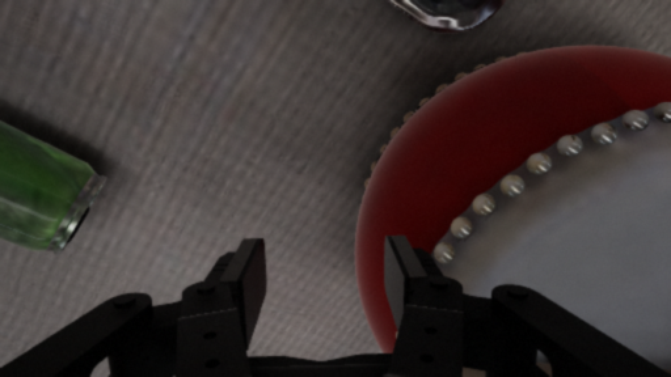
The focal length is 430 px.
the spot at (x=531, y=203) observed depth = 7 inches
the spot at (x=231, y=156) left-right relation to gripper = left
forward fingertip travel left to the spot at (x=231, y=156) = 5 inches
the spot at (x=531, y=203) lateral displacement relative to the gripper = right: 3 inches
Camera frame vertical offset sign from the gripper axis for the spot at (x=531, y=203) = up
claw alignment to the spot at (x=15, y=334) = left: 9 inches, down: 5 inches
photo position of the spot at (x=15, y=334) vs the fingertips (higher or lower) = lower
